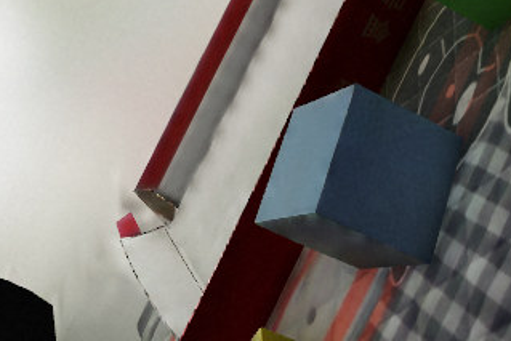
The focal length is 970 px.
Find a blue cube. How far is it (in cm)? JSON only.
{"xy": [345, 157], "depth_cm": 40.0}
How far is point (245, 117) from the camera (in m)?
0.700
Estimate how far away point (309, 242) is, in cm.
43.9
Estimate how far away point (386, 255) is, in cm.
41.8
